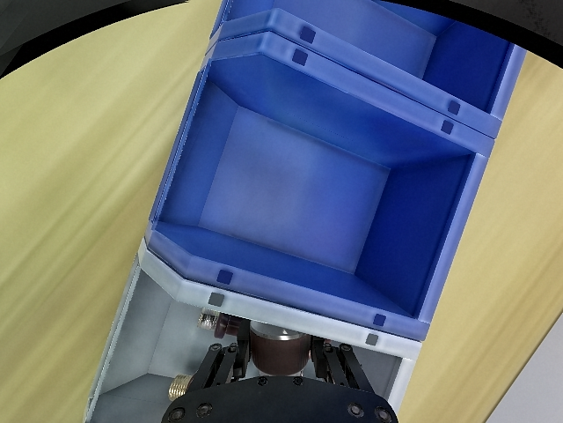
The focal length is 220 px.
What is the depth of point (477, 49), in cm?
15.1
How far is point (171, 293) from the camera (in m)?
0.11
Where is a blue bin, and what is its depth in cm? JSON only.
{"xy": [327, 204], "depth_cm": 19.4}
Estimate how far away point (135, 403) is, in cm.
15.5
